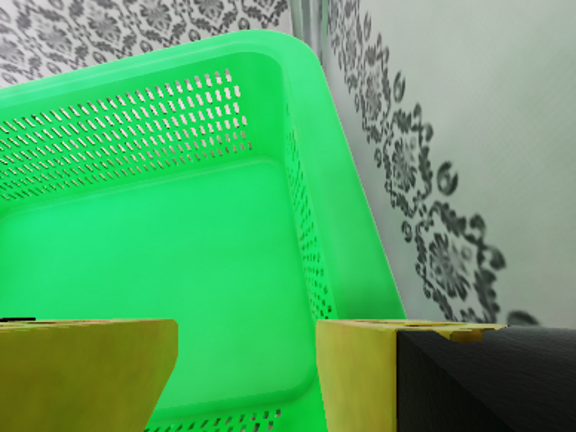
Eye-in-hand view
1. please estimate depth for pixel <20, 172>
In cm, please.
22.5 cm
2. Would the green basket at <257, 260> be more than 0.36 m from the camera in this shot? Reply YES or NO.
NO
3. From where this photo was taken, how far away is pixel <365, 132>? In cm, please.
20.1 cm
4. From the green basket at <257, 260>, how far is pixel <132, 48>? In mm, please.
302 mm
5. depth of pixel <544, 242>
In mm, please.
67 mm
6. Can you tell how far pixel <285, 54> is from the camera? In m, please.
0.157 m
